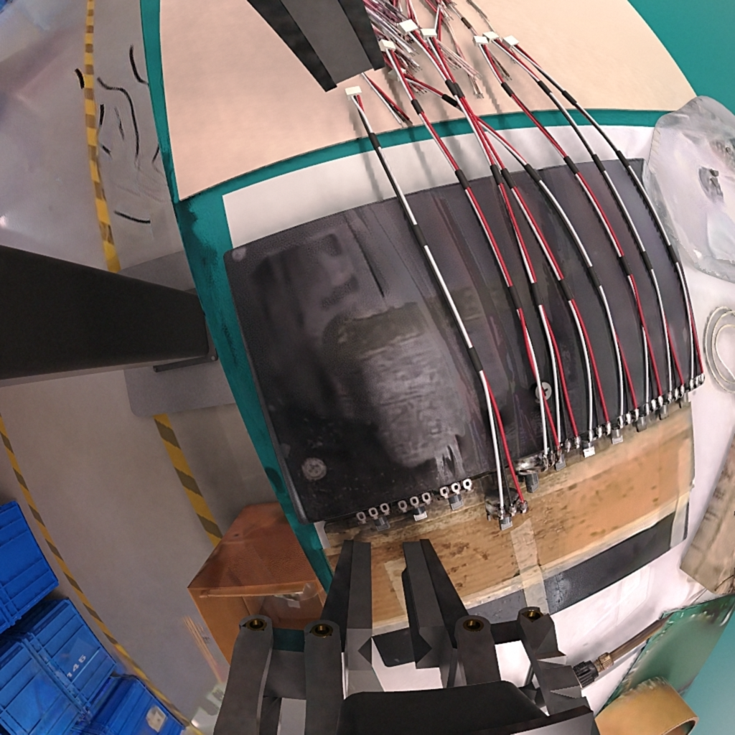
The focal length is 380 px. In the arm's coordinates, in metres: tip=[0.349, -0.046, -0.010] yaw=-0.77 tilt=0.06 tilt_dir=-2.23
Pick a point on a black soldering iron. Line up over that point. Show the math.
Black soldering iron: pixel (586, 672)
Where the gripper would land: (385, 550)
Error right in the picture ≈ 0.140 m
Error up in the picture ≈ -0.120 m
Picture right, in the arm's axes = (cos(yaw), sin(yaw)) = (cos(-0.77), sin(-0.77)) = (0.718, -0.696)
Picture up, in the arm's axes = (-sin(yaw), cos(yaw)) = (0.696, 0.718)
Move = error right × picture right + error up × picture up = 0.140 × (0.718, -0.696) + (-0.120) × (0.696, 0.718) = (0.017, -0.184) m
New position = tip + move = (0.349, -0.046) + (0.017, -0.184) = (0.366, -0.230) m
Length of the move = √(0.017² + (-0.184)²) = 0.185 m
Lined up before moving (within 0.02 m)? 0.185 ≥ 0.02, so no
